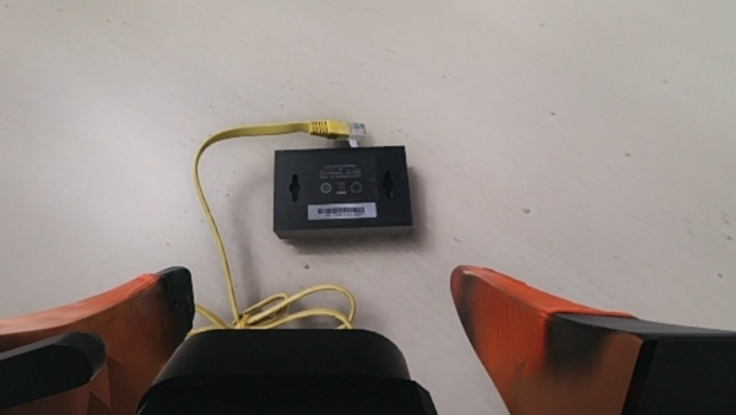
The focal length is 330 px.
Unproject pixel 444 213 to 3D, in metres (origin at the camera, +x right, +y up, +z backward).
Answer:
(0.049, -0.004, -0.223)

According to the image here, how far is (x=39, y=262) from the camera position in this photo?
0.621 ft

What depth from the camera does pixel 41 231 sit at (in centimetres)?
19.5

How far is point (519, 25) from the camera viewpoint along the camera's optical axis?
0.278m

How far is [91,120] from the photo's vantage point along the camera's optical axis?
22.2cm

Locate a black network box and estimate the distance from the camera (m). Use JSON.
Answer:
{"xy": [368, 179], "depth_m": 0.201}

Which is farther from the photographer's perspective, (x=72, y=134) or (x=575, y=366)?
(x=72, y=134)

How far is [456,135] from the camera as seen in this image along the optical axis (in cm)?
24.2

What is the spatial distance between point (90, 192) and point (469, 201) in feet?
0.843

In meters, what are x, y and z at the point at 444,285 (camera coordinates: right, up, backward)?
(0.046, -0.049, -0.208)

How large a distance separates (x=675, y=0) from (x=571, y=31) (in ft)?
0.310

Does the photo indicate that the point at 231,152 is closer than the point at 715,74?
Yes

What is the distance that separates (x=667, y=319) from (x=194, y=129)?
1.082ft

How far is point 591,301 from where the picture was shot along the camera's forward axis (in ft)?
0.700

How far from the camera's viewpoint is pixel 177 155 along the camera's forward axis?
220 mm

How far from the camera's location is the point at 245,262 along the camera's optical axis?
201 mm

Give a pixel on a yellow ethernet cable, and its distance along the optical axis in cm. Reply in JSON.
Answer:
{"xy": [345, 125], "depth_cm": 22.2}

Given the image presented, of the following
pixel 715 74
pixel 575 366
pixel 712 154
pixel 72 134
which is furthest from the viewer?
pixel 715 74

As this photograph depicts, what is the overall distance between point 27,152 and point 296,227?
0.206 metres
